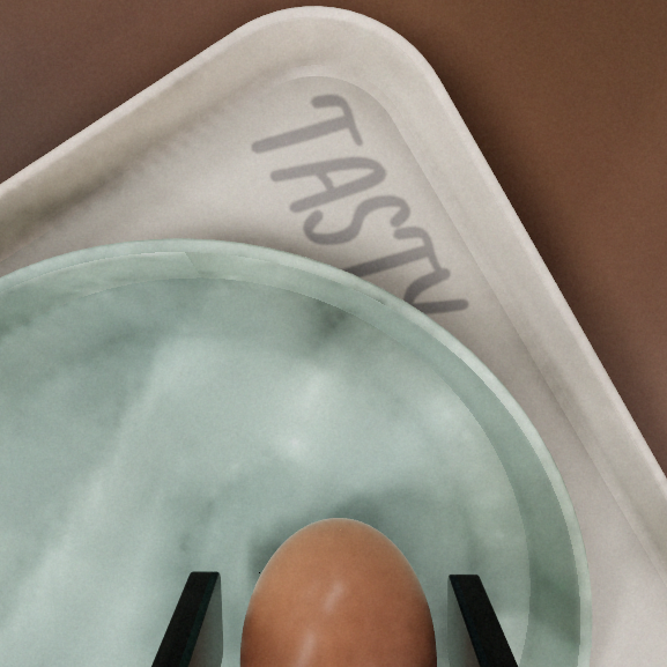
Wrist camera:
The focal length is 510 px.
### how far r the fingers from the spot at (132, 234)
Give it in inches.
4.0 in away.

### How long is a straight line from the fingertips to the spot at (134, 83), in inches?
5.4 in in a straight line.

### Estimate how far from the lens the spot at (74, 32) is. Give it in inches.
Roughly 5.0 in from the viewpoint.

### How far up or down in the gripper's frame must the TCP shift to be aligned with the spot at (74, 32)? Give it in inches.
You'd move 5.4 in up.

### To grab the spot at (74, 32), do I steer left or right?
That's left.

